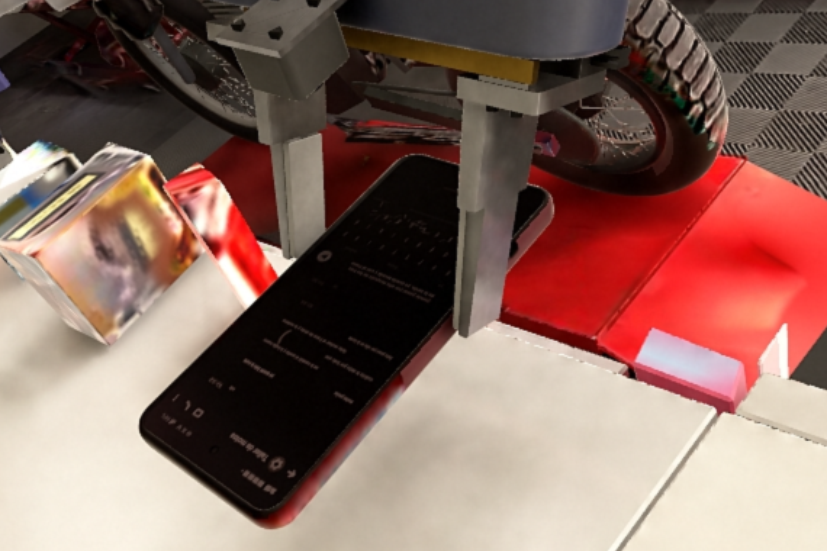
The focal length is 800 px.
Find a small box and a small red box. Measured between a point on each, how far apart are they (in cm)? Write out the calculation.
Small box: at (76, 264), depth ≈ 49.9 cm
Small red box: at (186, 193), depth ≈ 42.3 cm
Offset across the image ≈ 9.2 cm
Depth offset = 49.9 − 42.3 = 7.6 cm
Straight-line distance = √(offset across the image² + depth offset²) = √(9.2² + 7.6²) = 11.9 cm
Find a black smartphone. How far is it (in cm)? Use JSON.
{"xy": [347, 319], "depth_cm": 29.6}
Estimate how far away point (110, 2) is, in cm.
189.2
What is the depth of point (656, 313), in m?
1.597
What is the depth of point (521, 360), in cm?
37.5
